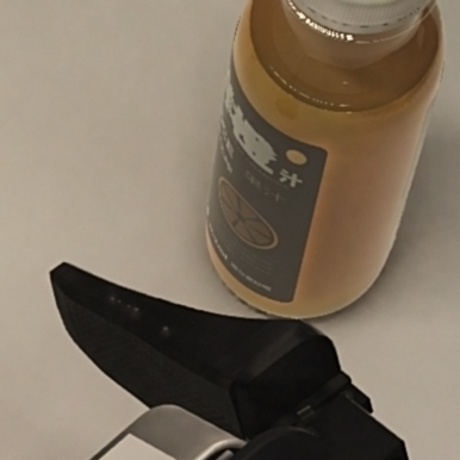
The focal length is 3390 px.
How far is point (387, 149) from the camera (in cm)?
85.0
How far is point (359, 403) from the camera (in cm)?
69.4
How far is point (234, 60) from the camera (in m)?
0.852
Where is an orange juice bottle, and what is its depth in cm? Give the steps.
Location: (279, 180)
Edges: (218, 135), (415, 167)
Size in pixels = sqrt((415 - 218)^2 + (167 - 135)^2) = 200 px
Real size: about 5.2 cm
Depth = focal length * real size / size in pixels = 3390 * 5.2 / 200 = 88.1 cm
